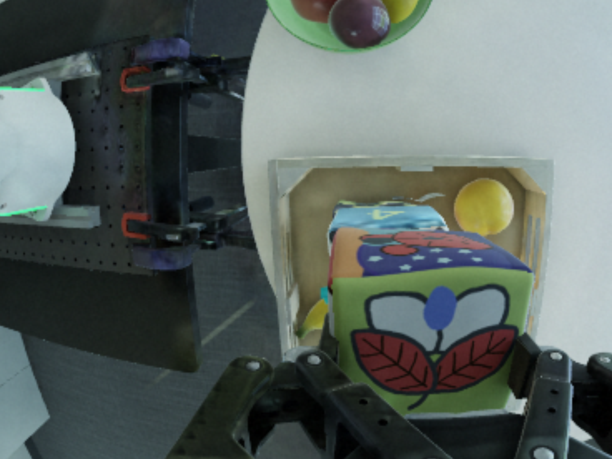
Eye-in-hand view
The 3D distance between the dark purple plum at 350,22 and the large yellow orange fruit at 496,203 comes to 20.9 centimetres.
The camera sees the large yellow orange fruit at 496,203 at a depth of 31.3 centimetres.
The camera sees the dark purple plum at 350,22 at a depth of 26.7 centimetres.
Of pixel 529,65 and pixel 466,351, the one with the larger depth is pixel 529,65.
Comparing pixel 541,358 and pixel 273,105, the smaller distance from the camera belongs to pixel 541,358.
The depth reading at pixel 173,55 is 35.6 centimetres.
